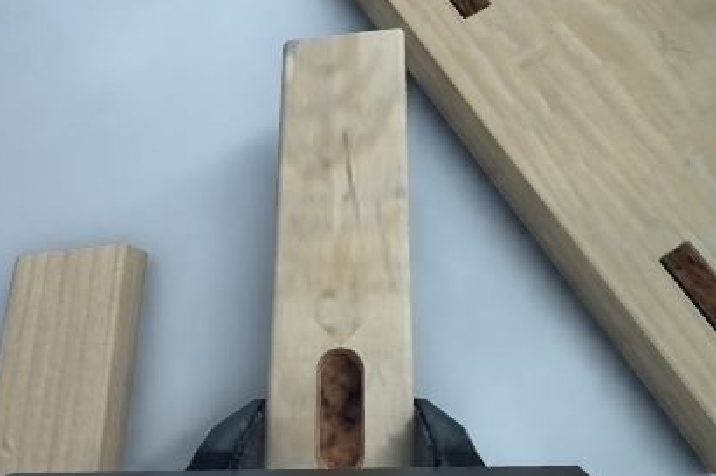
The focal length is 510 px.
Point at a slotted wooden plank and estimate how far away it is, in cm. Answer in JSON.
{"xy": [355, 306], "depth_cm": 12.3}
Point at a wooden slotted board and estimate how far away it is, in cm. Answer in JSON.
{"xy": [640, 77], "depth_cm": 17.4}
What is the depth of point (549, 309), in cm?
17.4
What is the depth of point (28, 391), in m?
0.148
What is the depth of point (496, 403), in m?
0.166
